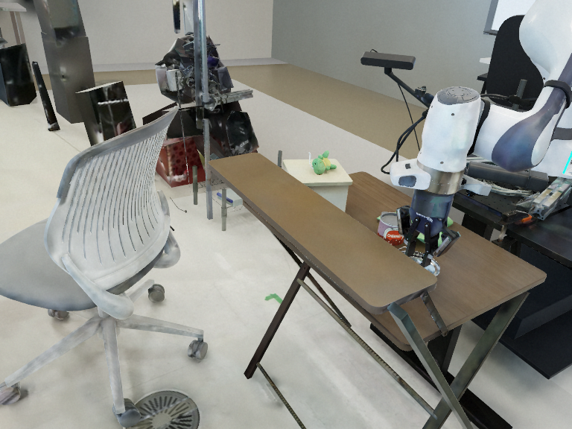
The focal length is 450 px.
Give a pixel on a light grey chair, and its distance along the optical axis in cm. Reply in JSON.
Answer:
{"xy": [89, 263], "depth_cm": 117.0}

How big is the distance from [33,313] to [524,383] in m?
1.892

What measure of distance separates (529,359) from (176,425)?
1.175 m

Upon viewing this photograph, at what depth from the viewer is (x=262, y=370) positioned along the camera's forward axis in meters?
1.522

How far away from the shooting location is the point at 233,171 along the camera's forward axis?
1.077 metres

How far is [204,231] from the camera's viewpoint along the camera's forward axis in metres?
2.421

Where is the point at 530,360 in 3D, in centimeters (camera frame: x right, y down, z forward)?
(82.2, 48.9, 150.5)

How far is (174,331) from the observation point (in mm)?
1590

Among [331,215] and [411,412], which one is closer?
[331,215]

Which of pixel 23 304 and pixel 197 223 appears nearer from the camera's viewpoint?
pixel 23 304

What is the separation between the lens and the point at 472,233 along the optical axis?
3.734 feet

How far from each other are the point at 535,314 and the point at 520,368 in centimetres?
26.2

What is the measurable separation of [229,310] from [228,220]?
0.773 m

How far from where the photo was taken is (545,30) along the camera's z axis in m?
0.796

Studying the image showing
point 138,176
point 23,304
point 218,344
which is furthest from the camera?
point 23,304

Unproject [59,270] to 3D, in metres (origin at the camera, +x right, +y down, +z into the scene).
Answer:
(-0.652, 0.162, 1.290)

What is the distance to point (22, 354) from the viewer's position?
1.591 meters

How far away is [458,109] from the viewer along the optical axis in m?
0.741
